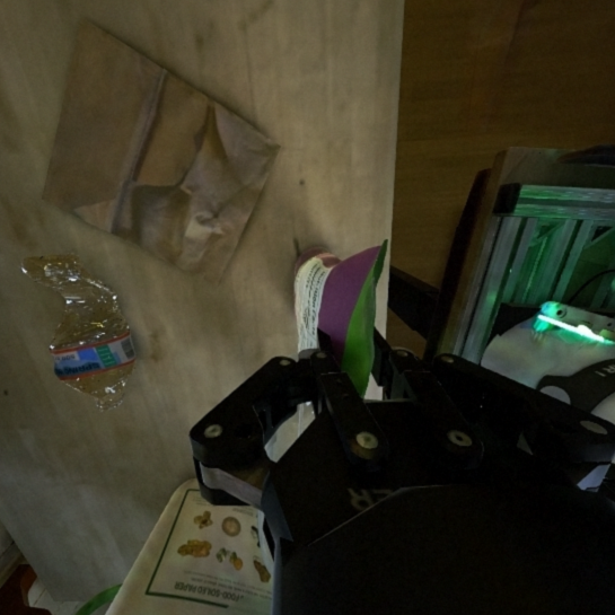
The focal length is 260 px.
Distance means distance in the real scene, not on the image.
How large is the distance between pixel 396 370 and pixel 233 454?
76mm

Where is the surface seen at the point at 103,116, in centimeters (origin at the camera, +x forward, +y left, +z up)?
(24.4, 19.7, 18.1)

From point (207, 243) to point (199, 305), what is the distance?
0.247 ft

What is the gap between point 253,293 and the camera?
1.022 ft

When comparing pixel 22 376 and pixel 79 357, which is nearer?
pixel 79 357

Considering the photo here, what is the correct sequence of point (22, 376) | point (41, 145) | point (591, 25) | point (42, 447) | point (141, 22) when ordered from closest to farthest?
point (141, 22), point (41, 145), point (22, 376), point (42, 447), point (591, 25)

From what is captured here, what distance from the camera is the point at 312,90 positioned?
0.839 ft

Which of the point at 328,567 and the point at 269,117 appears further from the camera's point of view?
the point at 269,117

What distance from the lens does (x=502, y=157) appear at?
0.402 metres

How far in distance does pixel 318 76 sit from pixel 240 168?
0.353 ft

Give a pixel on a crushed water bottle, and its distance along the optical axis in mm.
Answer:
(97, 339), 276 mm

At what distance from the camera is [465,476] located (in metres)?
0.071

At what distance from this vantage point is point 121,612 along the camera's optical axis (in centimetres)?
23.5

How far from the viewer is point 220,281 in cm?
30.3

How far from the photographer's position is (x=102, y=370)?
0.283 m

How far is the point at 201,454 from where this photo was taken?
0.077 m

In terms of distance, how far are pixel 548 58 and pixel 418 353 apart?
1.199 metres

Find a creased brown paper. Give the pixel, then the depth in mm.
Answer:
(156, 130), 250 mm

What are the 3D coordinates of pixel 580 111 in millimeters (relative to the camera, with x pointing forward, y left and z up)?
(1086, -997, 721)
